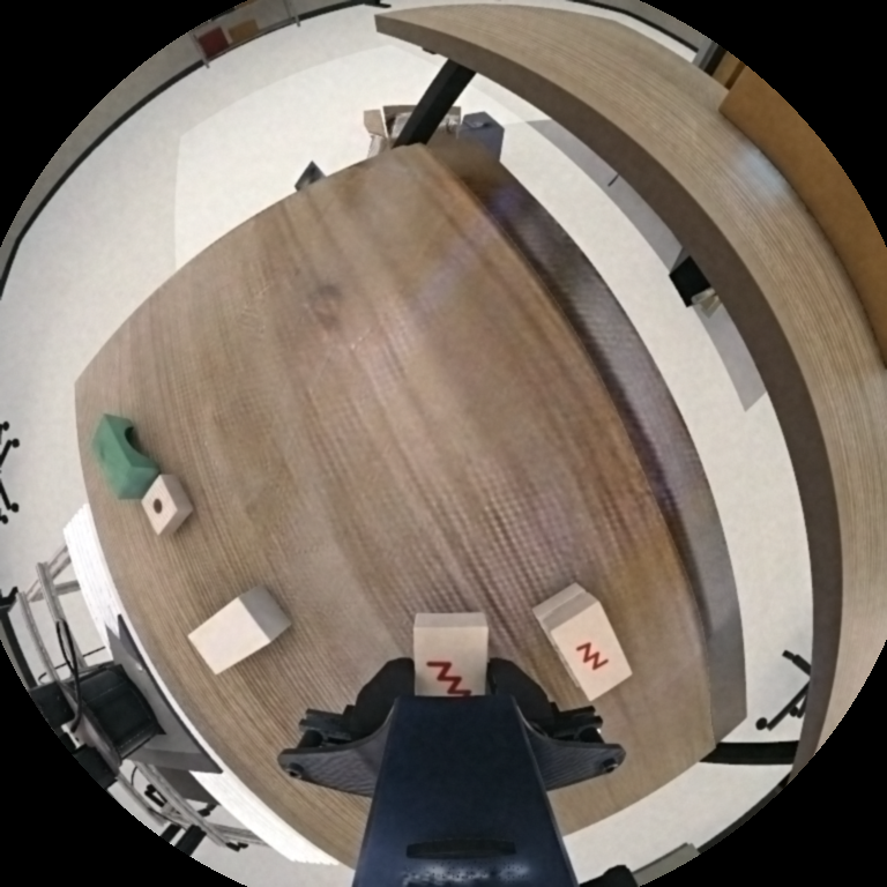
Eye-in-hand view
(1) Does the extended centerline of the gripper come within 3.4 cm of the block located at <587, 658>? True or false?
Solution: false
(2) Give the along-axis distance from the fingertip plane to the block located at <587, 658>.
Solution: 1.5 cm
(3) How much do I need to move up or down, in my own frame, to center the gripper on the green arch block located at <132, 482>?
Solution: up: 8.0 cm
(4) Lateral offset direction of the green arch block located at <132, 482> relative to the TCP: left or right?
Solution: left
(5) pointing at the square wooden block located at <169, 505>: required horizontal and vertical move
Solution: left: 17.7 cm / up: 6.7 cm
